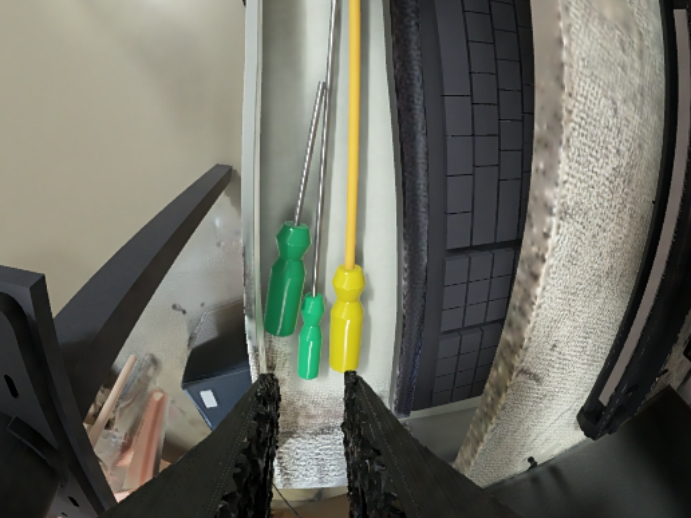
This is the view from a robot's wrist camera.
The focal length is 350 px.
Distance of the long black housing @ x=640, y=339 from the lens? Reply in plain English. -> Depth: 0.136 meters.
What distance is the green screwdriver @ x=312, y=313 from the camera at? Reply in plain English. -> Estimated at 0.230 meters.
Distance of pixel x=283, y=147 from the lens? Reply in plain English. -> Depth: 0.199 meters.
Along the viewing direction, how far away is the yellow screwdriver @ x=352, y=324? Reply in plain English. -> Estimated at 0.232 meters.
